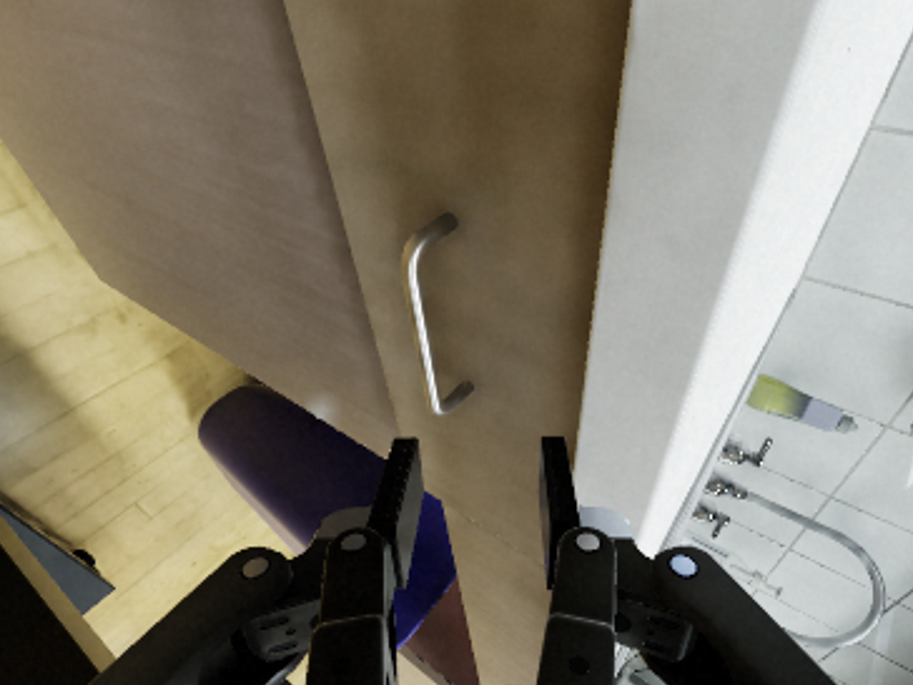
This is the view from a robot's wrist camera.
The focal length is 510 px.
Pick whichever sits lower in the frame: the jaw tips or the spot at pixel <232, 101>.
the jaw tips

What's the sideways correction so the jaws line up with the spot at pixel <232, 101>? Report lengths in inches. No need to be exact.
5 inches left

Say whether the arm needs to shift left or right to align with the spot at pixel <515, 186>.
right

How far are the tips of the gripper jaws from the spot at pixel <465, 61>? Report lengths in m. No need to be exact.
around 0.13 metres

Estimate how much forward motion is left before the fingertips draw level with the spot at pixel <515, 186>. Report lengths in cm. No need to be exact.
around 8 centimetres

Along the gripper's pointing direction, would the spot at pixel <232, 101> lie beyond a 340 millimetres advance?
no

